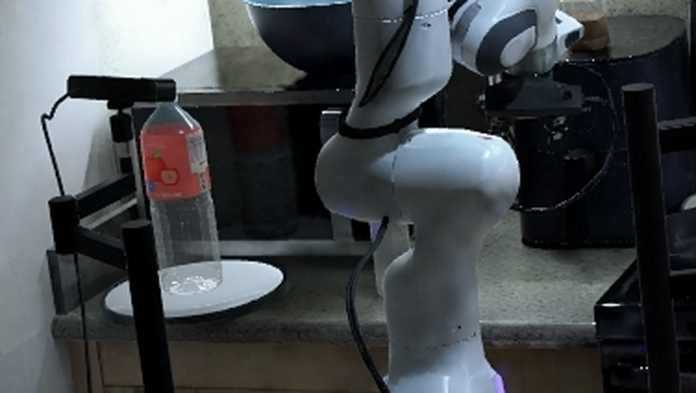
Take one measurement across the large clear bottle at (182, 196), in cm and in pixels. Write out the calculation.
Physical size ~ 8.8 cm
Endpoints: (149, 201), (210, 192)
Apparent size = sqrt((210 - 149)**2 + (201 - 192)**2) = 62 px
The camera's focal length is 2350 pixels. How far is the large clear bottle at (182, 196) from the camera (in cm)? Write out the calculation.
Distance from the camera = focal length * physical size / apparent size = 2350 * 8.8 / 62 = 333.5 cm
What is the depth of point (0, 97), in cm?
332.0
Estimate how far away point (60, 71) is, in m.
3.47
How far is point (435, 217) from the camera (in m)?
2.69
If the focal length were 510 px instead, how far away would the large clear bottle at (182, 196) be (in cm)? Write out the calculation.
Distance from the camera = focal length * physical size / apparent size = 510 * 8.8 / 62 = 72.4 cm
